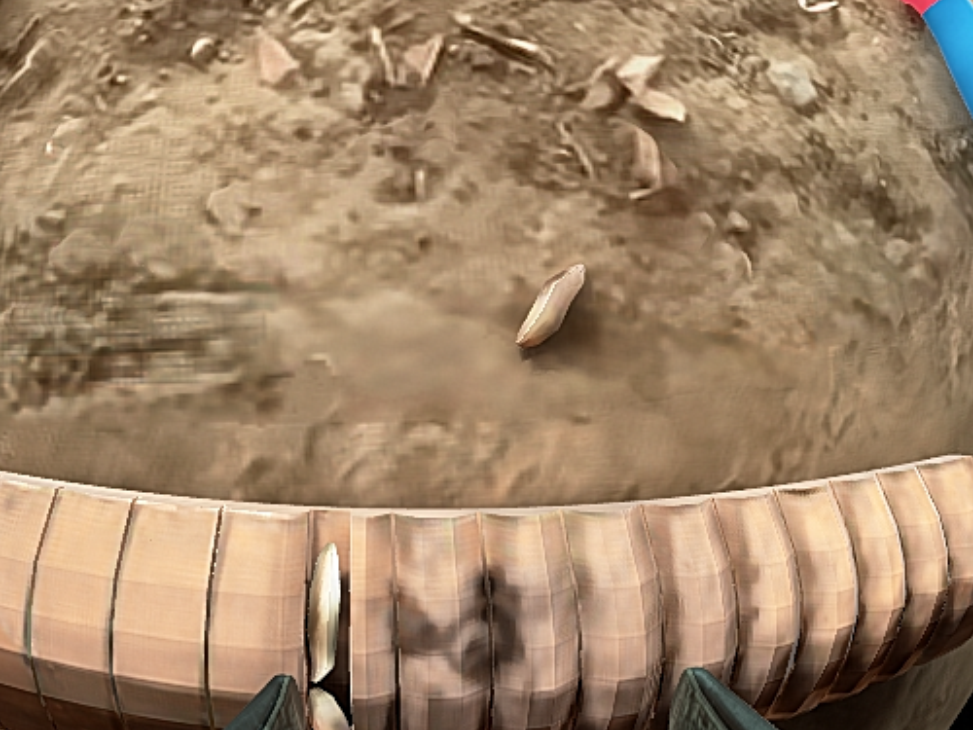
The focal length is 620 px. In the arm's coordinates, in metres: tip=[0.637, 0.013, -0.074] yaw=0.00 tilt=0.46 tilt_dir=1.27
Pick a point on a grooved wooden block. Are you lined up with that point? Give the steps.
Grooved wooden block: at (460, 670)
Spot straight below the gripper: (464, 658)
Offset right in the picture ≈ -0.001 m
Offset up in the picture ≈ -0.003 m
Picture right, in the arm's axes = (cos(yaw), sin(yaw)) = (cos(0.00), sin(0.00)) = (1.000, 0.000)
Picture up, in the arm's axes = (-sin(yaw), cos(yaw)) = (0.000, 1.000)
Move = offset right · picture right + offset up · picture up = -0.001 · (1.000, 0.000) + (-0.003) · (0.000, 1.000) = (-0.001, -0.003) m
New position = tip + move = (0.637, 0.013) + (-0.001, -0.003) = (0.636, 0.010) m
Distance to move = √((-0.001)² + (-0.003)²) = 0.003 m
Lined up (within 0.02 m)? 0.003 < 0.02, so yes
